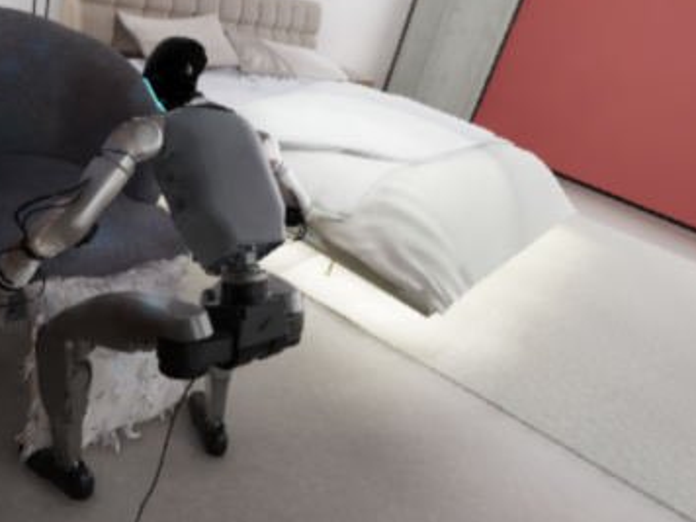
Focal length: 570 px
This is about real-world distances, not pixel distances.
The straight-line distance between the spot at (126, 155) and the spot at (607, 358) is 2.27 meters.
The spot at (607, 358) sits 2.59 meters from the camera.
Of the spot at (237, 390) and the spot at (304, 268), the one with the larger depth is the spot at (304, 268).
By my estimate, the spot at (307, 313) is 2.14 meters from the camera.
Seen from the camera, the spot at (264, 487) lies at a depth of 1.42 meters.
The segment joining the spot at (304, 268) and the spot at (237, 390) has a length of 0.83 meters.
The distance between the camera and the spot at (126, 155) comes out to 0.91 meters.
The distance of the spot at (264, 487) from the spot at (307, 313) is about 0.80 meters.
